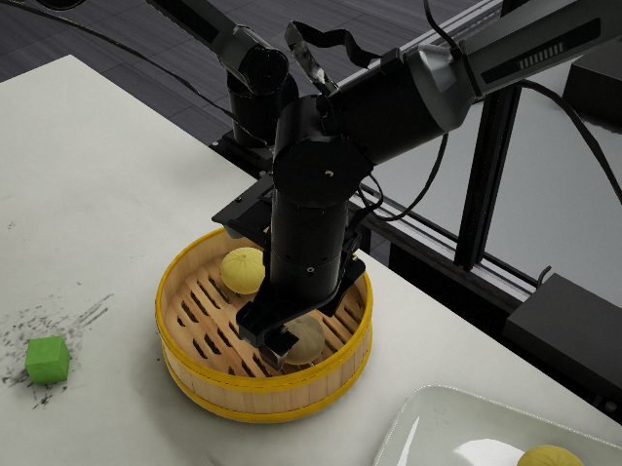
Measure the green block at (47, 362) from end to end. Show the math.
Actual size ≈ 4.7 cm
Endpoints: (44, 337), (50, 383)
Size in pixels = √((50 − 44)² + (383 − 337)²) = 46 px
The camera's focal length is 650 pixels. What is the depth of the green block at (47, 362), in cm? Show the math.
Distance = focal length × actual size / size in pixels = 650 × 4.7 / 46 = 66.4 cm
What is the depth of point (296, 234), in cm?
47.2
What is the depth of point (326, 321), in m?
0.659
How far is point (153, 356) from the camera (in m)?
0.674
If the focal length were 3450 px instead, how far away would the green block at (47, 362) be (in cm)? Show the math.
Distance = focal length × actual size / size in pixels = 3450 × 4.7 / 46 = 352.5 cm
